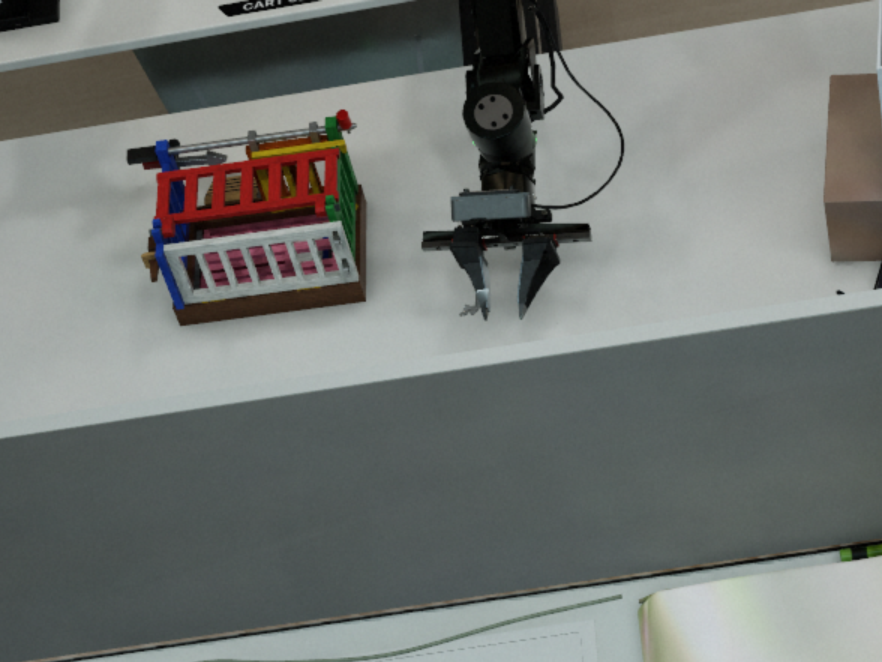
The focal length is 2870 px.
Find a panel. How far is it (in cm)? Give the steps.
Location: (335, 276)
Edges: (173, 274), (350, 250)
Apparent size = sqrt((350 - 173)**2 + (274 - 250)**2) = 179 px
Real size ~ 18.3 cm
Depth = focal length * real size / apparent size = 2870 * 18.3 / 179 = 293.4 cm
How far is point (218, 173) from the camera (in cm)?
292.4
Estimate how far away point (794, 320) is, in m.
2.398
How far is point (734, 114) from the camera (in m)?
3.026
